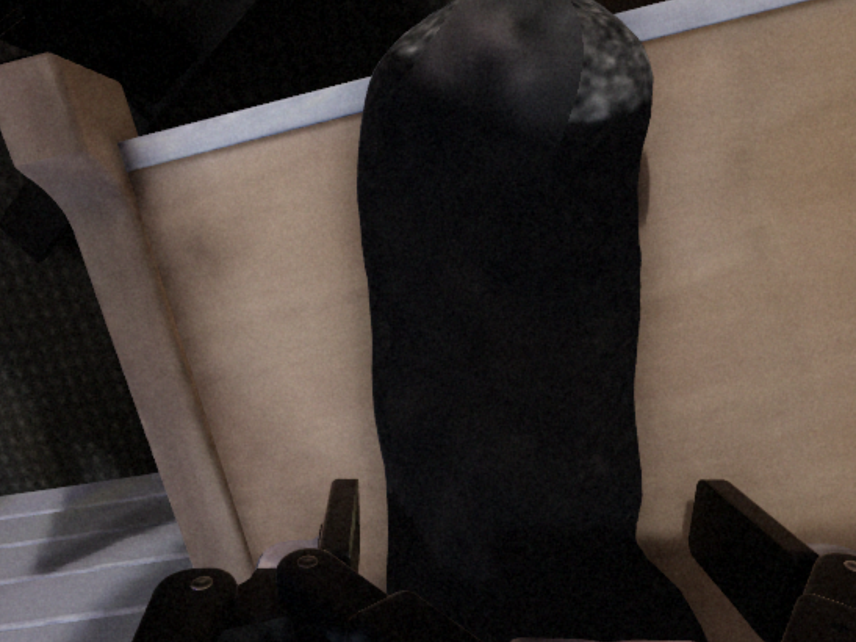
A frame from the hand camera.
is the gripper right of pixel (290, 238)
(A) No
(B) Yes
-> B
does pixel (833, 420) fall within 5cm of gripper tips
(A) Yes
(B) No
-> B
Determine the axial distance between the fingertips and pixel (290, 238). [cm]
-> 1.8cm.
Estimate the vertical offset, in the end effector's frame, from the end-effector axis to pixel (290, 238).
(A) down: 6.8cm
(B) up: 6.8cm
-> B
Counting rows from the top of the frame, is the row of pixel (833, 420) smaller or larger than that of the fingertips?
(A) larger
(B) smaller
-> B
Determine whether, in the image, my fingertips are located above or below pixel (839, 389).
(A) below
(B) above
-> A
